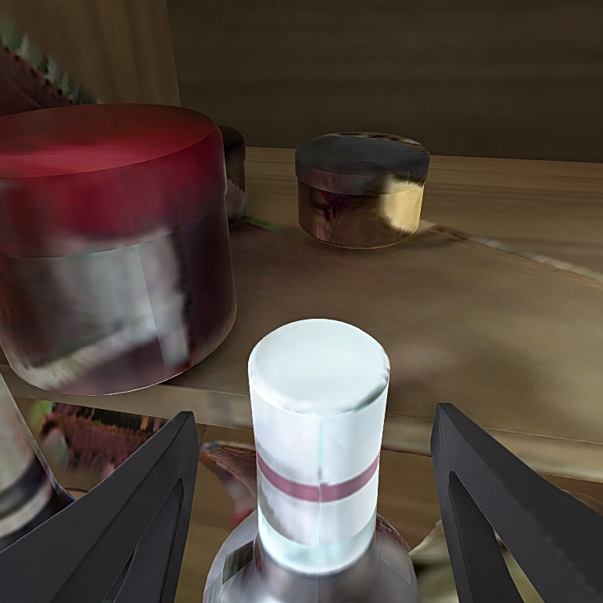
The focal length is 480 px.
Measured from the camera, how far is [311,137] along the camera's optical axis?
334 mm

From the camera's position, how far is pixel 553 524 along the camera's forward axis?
0.210 ft

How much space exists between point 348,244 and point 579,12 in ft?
0.661

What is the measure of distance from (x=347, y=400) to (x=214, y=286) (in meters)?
0.064

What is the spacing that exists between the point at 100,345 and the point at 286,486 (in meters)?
0.060

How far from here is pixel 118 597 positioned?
91 millimetres

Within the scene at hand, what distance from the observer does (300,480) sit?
0.332 ft

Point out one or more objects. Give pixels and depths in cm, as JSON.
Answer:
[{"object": "red-lidded tub", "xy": [148, 216], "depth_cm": 11.1}, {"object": "small round jar", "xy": [364, 183], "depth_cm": 19.1}]

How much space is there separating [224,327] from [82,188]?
0.063m

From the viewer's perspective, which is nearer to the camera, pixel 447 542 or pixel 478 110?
pixel 447 542

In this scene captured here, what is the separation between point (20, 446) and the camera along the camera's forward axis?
0.135 m

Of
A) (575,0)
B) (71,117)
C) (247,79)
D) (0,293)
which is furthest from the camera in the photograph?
(247,79)

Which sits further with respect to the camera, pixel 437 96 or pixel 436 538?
pixel 437 96

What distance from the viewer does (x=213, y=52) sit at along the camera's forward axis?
12.43 inches

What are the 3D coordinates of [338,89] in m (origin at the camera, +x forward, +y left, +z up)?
(0.314, -0.024, 0.139)

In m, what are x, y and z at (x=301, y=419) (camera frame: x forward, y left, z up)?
(0.091, 0.000, -0.022)

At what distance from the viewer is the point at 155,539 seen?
0.318 feet

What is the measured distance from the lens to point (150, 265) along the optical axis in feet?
0.389
